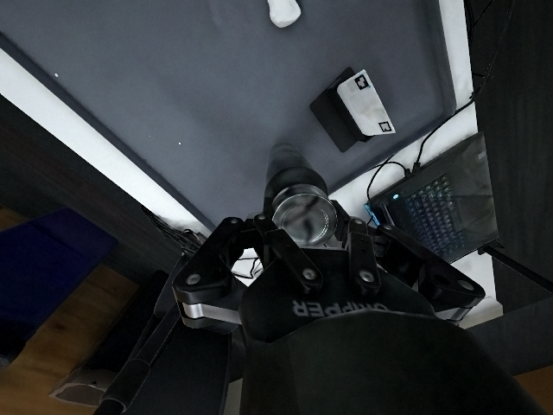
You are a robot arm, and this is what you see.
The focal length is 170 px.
Q: Is the cable at x=503, y=31 nearer than 10 cm to the camera or not?
[1] No [2] Yes
A: 1
Q: Do you think the black laptop at x=435, y=210 or the white rectangular panel at x=367, y=112 is closer to the camera?
[1] the white rectangular panel [2] the black laptop
A: 1
Q: The spot at x=389, y=164 or the black stand at x=334, y=107: which one is farther away from the camera?
[1] the spot at x=389, y=164 [2] the black stand at x=334, y=107
A: 1
Q: Let me know whether the spot at x=341, y=121 is farther from the camera than 90 cm.
[1] No [2] Yes
A: 1
Q: How far is the spot at x=133, y=92 from where the picture was taken?
[1] 15.7 cm [2] 32.9 cm [3] 7.5 cm
A: 2
Q: Tell me the distance from the viewpoint to the spot at x=190, y=403.
[1] 160.9 cm [2] 77.5 cm [3] 334.0 cm
A: 2
Q: What's the depth to the spot at x=235, y=65?
[1] 50.1 cm [2] 32.0 cm [3] 78.5 cm
A: 2
Q: Need depth of the spot at x=19, y=138 from the camera.
[1] 100.5 cm [2] 223.7 cm [3] 149.9 cm
A: 1
